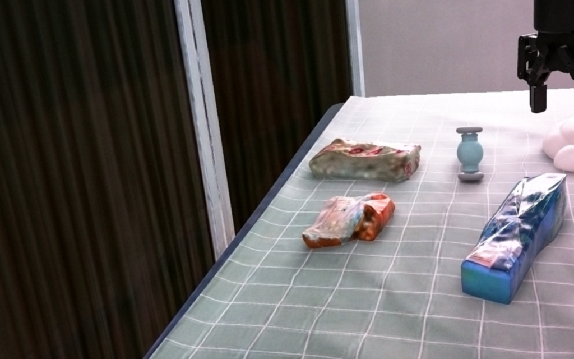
### What's the straight distance from the brown snack bag near (x=361, y=167) over to the blue toy hammer near (x=473, y=152)? No need to be exact. Write numbers in words.
fifteen centimetres

### What distance separates the blue snack package near (x=490, y=268) from the camera? No need to be exact. Write numbers in words.
sixty centimetres

### Check which of the brown snack bag near (x=361, y=167) and the surface at (x=276, y=266) is farther from the camera.
the brown snack bag near (x=361, y=167)

### At what distance from the camera does the blue toy hammer near (x=473, y=152) appear? No need to be exact. Write numbers in words.
eighty-eight centimetres

### I'd like the distance from the camera to the surface at (x=213, y=276). No need to be exact. Write numbers in words.
seventy-two centimetres

### Find which of the surface at (x=384, y=210) and the surface at (x=276, y=45) lies farther from the camera.
the surface at (x=276, y=45)

### Compute the depth of the surface at (x=443, y=35) in camera coordinates. No need to be exact. Write numbers in words.
two hundred seventy-two centimetres

